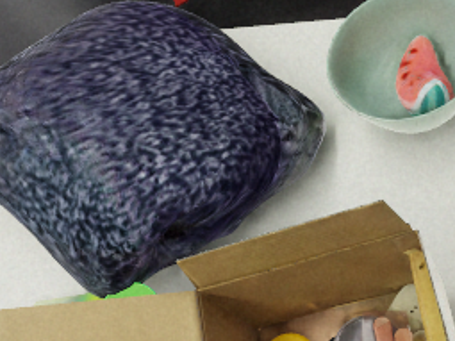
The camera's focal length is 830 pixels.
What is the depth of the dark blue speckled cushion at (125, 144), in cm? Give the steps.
True span ≈ 30.9 cm
Edge pixels: (34, 237), (231, 39)
Apparent span = sqrt((231 - 34)^2 + (237 - 39)^2) = 279 px
Distance = focal length * true span / apparent span = 830 * 30.9 / 279 = 91.9 cm
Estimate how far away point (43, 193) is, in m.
0.878
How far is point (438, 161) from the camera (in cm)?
89.1
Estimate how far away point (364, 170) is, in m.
0.920
